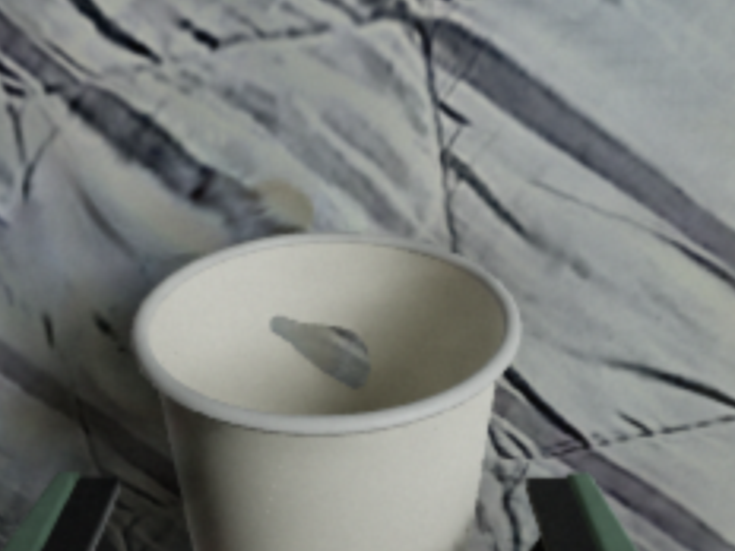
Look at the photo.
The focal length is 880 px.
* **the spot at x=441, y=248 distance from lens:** 19.0cm.
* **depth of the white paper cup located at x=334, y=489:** 14.6cm.
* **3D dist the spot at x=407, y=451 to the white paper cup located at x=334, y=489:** 1.3cm.
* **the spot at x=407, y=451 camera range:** 14.6cm.
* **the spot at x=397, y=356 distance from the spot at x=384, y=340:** 0.5cm.
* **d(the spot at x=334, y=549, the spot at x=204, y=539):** 2.8cm.
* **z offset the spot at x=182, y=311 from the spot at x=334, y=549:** 2.8cm.
